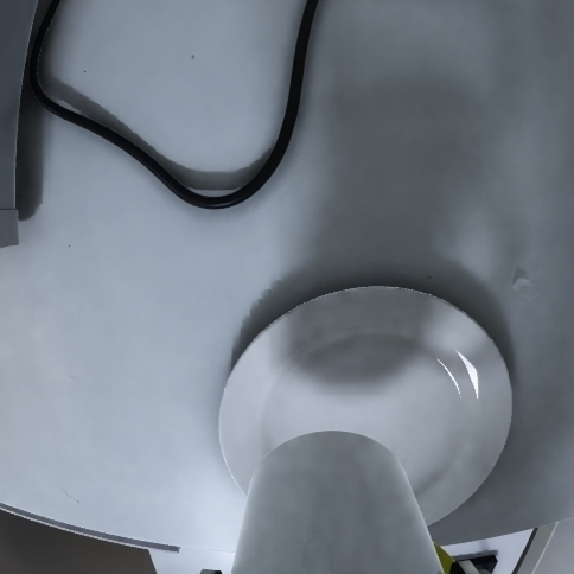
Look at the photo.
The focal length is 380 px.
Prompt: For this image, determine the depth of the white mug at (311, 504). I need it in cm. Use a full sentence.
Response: From the viewpoint of this photo, the white mug at (311, 504) is 11.3 cm away.

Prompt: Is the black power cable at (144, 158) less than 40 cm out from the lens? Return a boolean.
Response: True

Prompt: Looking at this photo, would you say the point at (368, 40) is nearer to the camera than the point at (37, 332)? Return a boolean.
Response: True

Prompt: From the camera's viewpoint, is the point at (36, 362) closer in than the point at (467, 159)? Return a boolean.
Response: False

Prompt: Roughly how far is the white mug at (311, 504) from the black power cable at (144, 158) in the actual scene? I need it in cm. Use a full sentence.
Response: Measured in 3D, the distance from the white mug at (311, 504) to the black power cable at (144, 158) is 20.0 cm.

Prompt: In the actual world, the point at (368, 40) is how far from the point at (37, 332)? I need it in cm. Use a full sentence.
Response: From the point at (368, 40) to the point at (37, 332) it is 29.8 cm.

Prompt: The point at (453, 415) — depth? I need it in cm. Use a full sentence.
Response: Looking through the camera, the point at (453, 415) is about 22.0 cm away.

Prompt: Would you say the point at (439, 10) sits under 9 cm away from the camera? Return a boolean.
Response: False

